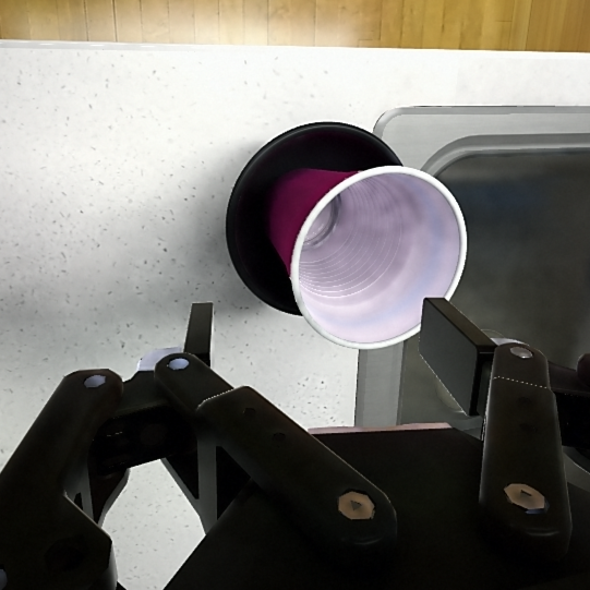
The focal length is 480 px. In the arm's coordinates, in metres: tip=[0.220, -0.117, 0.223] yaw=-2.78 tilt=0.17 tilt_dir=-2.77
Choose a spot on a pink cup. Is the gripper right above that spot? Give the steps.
Pink cup: pixel (376, 251)
Going straight down, the gripper lands at: (236, 224)
Offset right in the picture ~ 0.083 m
Offset up in the picture ~ -0.015 m
Picture right, in the arm's axes = (cos(yaw), sin(yaw)) = (cos(-2.78), sin(-2.78)) = (-0.935, -0.354)
Picture up, in the arm's axes = (-sin(yaw), cos(yaw)) = (0.354, -0.935)
Move = offset right * picture right + offset up * picture up = 0.083 * (-0.935, -0.354) + (-0.015) * (0.354, -0.935) = (-0.083, -0.015) m
New position = tip + move = (0.220, -0.117) + (-0.083, -0.015) = (0.137, -0.132) m
Distance to move = sqrt((-0.083)**2 + (-0.015)**2) = 0.084 m
Lined up (within 0.02 m)? 0.084 >= 0.02, so no
